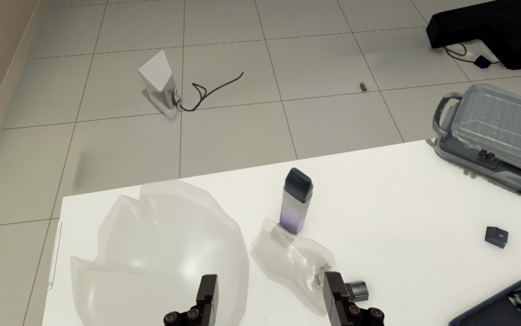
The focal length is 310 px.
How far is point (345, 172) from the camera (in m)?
0.36
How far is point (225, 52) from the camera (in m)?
1.60
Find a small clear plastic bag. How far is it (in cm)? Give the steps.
Pixel: (299, 252)
Edges: (285, 278), (315, 241)
Size in the image = √((315 − 285)² + (278 − 241)²) = 48 px
Real size ≈ 4.4 cm
Depth = focal length × real size / size in the image = 310 × 4.4 / 48 = 28.4 cm
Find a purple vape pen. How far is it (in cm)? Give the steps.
Pixel: (296, 218)
Edges: (280, 208), (306, 214)
Size in the image = √((306 − 280)² + (214 − 208)²) = 27 px
Real size ≈ 2.5 cm
Depth = focal length × real size / size in the image = 310 × 2.5 / 27 = 28.7 cm
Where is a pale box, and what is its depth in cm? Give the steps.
Pixel: (169, 103)
Edges: (150, 59), (173, 118)
Size in the image = √((173 − 150)² + (118 − 59)²) = 63 px
Real size ≈ 25.8 cm
Depth = focal length × real size / size in the image = 310 × 25.8 / 63 = 127.0 cm
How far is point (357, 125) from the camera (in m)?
1.34
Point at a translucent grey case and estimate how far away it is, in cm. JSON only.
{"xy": [468, 145], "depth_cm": 33.9}
